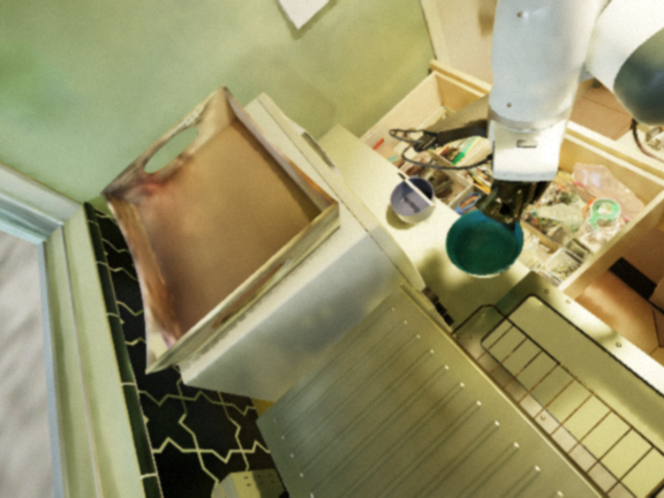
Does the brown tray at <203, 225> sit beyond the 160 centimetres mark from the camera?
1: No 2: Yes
1

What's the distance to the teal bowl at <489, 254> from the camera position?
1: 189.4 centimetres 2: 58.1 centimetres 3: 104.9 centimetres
2

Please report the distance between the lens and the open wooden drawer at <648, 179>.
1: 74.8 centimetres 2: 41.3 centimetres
1

